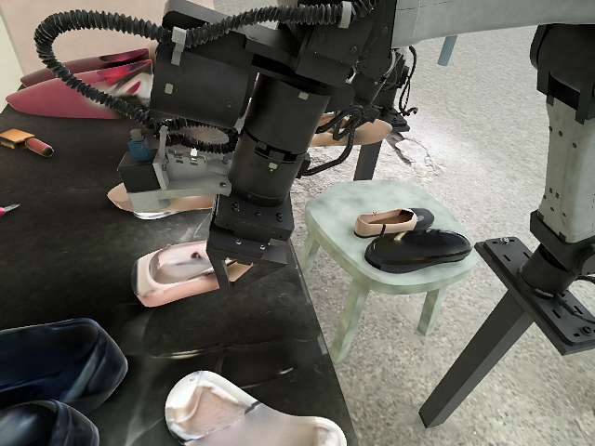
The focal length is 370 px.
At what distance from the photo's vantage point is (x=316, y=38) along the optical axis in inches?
8.63

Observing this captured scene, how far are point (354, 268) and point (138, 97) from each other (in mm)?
628

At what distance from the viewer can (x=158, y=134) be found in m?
0.292

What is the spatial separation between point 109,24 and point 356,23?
0.459 feet

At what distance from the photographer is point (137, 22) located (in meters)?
0.210

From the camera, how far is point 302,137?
0.936ft

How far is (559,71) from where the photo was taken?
0.333 m

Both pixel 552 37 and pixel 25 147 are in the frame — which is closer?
pixel 552 37

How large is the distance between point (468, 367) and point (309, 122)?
660mm

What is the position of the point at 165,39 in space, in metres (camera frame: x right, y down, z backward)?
(-0.076, -0.106, -0.216)

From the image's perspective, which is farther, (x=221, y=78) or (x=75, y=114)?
(x=75, y=114)

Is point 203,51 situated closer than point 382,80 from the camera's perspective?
Yes

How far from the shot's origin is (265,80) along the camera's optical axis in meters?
0.265

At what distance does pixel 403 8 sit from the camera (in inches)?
9.21

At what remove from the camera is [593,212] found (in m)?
0.433

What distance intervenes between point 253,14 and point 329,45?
0.047 m

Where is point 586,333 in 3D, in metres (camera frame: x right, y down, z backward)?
(0.393, 0.150, -0.509)
